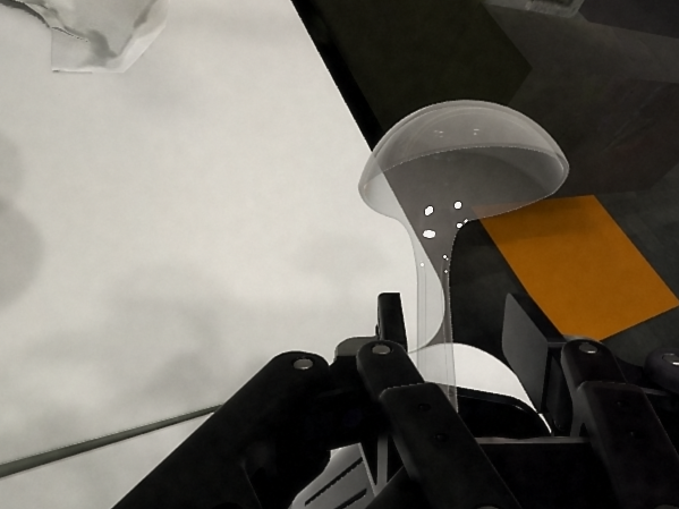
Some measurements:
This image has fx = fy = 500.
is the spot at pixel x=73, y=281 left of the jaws yes
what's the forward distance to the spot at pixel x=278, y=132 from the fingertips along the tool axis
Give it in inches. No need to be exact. ~10in
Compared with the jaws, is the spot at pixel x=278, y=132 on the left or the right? left
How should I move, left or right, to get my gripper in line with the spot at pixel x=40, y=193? left
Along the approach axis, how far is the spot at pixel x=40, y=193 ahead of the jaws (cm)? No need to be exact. ~13cm
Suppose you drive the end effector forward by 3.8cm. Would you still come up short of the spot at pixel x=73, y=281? yes
